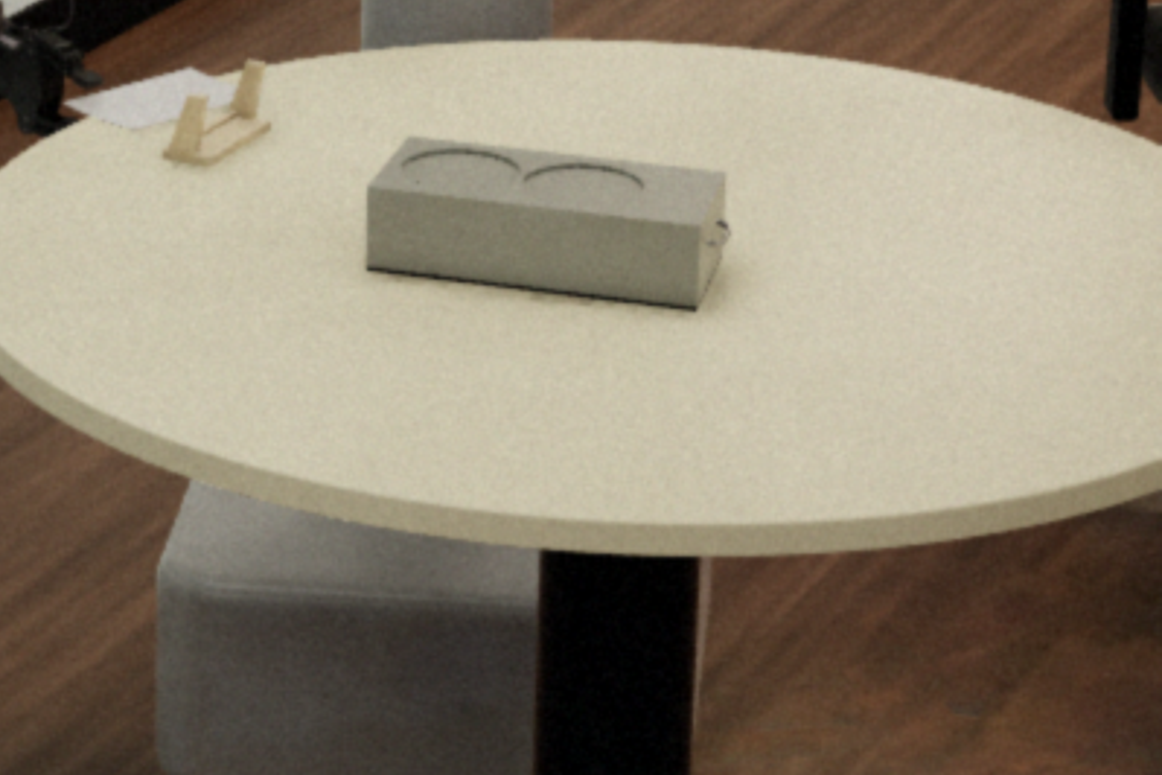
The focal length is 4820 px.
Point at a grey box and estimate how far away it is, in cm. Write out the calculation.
Position in the image: (496, 237)
Endpoints: (367, 199), (725, 243)
Size in pixels = sqrt((725 - 367)^2 + (243 - 199)^2) = 361 px
Real size: about 26.4 cm
Distance = focal length * real size / size in pixels = 4820 * 26.4 / 361 = 352.5 cm
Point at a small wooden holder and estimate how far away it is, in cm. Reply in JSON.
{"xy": [222, 129], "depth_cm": 384.4}
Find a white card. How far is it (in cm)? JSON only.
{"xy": [152, 97], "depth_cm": 394.3}
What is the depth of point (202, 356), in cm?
340.5
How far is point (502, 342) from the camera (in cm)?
343.8
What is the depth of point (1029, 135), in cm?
387.9
